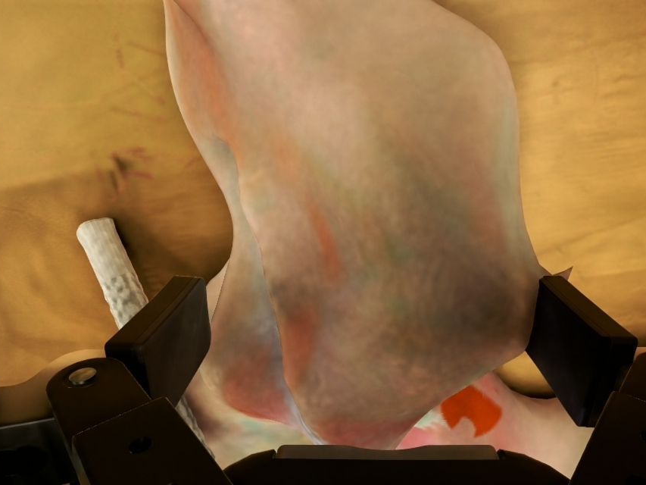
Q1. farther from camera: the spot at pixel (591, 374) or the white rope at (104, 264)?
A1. the white rope at (104, 264)

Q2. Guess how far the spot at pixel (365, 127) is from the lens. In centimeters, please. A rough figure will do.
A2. 10 cm

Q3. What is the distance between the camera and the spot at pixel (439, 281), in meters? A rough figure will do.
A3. 0.10 m

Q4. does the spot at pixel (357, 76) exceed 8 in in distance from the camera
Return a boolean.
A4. false

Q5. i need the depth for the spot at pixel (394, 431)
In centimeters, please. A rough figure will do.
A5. 13 cm

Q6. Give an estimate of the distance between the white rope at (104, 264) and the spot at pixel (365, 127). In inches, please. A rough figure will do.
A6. 5 in

